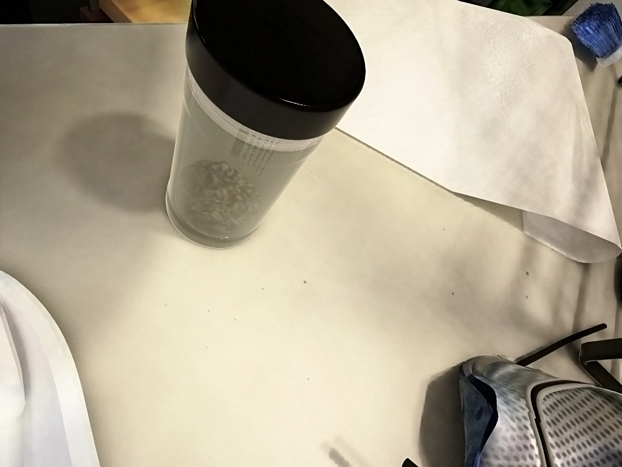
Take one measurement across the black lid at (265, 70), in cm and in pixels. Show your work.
Real size ≈ 4.8 cm
Edges: (190, 70), (365, 70)
Size in the image = 365 − 190 = 175 px
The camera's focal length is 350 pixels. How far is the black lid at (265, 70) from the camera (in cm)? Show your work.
Depth = focal length × real size ÷ size in the image = 350 × 4.8 ÷ 175 = 9.6 cm
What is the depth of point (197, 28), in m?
0.08
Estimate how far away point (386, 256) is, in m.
0.21
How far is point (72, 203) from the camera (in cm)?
15.2
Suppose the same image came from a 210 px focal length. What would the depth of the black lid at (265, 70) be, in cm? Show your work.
Depth = focal length × real size ÷ size in the image = 210 × 4.8 ÷ 175 = 5.8 cm
